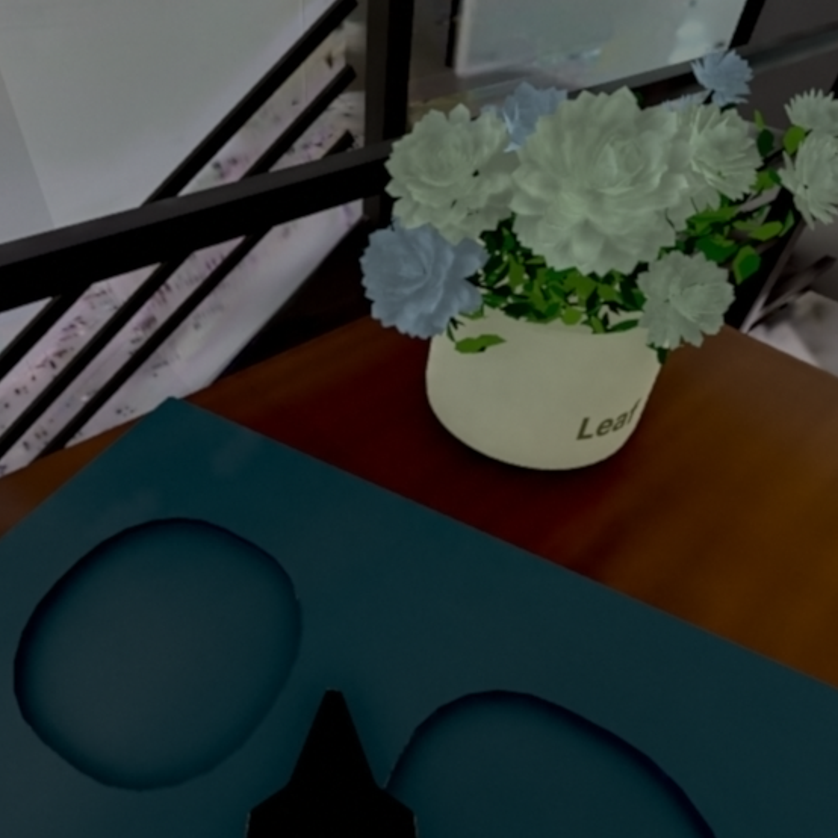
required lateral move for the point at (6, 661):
left
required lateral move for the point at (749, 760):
right
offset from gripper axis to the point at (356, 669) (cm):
right 0.6; down 1.5
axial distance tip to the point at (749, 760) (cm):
0.5
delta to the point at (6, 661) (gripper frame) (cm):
left 8.6; down 1.4; forward 2.5
